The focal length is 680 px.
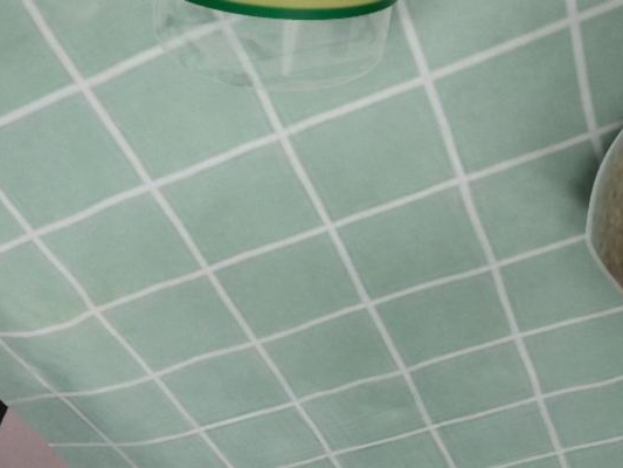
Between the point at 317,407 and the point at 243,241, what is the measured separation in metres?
0.091

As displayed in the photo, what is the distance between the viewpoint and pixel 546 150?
217 mm

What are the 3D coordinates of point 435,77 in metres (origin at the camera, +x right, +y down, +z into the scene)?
(0.037, -0.046, 0.202)

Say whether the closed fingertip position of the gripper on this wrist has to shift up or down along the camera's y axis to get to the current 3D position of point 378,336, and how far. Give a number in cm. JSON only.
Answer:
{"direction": "down", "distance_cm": 2.9}

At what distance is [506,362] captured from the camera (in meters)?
0.274

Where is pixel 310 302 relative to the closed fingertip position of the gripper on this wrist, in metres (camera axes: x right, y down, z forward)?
(0.002, 0.015, 0.176)

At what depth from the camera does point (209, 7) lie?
0.444 ft

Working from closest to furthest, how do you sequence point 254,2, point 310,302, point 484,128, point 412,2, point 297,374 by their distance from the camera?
point 254,2 → point 412,2 → point 484,128 → point 310,302 → point 297,374

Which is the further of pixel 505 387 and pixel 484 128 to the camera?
pixel 505 387

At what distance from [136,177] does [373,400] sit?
137mm

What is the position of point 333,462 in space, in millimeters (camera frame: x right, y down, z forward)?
(10, 104, 313)

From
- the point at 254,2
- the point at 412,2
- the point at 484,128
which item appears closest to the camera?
the point at 254,2

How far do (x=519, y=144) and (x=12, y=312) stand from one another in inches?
7.57

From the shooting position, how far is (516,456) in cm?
31.0

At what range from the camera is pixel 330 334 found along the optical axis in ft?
0.867

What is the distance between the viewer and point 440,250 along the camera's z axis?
241mm

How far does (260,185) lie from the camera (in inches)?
8.86

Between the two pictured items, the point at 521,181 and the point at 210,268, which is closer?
the point at 521,181

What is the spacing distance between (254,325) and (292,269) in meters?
0.031

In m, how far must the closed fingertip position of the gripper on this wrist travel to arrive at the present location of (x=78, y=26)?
0.147

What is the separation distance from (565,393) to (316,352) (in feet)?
0.350

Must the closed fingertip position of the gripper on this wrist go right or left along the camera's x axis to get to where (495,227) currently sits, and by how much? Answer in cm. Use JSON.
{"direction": "right", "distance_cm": 6.5}

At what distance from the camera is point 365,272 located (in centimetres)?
24.7

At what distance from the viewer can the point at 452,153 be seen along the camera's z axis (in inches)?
8.57

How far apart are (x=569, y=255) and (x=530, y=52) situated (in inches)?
3.12

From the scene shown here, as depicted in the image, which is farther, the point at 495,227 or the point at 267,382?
the point at 267,382

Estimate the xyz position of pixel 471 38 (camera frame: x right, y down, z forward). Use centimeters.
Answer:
(4.6, -5.6, 19.5)
